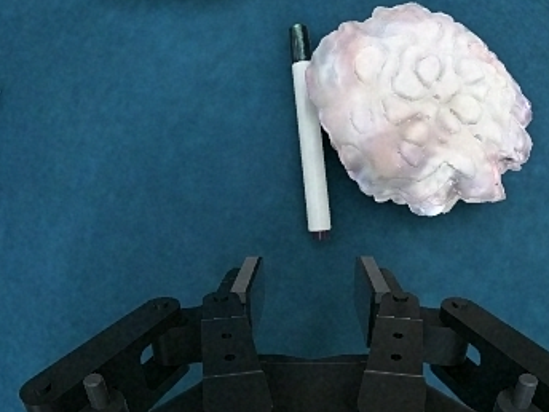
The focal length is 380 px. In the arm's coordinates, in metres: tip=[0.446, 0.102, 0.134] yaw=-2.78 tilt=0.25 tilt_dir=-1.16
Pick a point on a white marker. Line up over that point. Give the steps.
White marker: pixel (313, 128)
Spot straight below the gripper: (309, 260)
Gap right in the image ~ 0.002 m
Gap up in the image ~ 0.083 m
Image right, in the arm's axes = (cos(yaw), sin(yaw)) = (cos(-2.78), sin(-2.78)) = (-0.935, -0.354)
Image up, in the arm's axes = (-sin(yaw), cos(yaw)) = (0.354, -0.935)
Move = gap right * image right + gap up * image up = 0.002 * (-0.935, -0.354) + 0.083 * (0.354, -0.935) = (0.028, -0.078) m
New position = tip + move = (0.446, 0.102) + (0.028, -0.078) = (0.474, 0.024) m
Distance to move = sqrt(0.028**2 + (-0.078)**2) = 0.083 m
Lined up to begin with (within 0.02 m)? 0.083 >= 0.02, so no
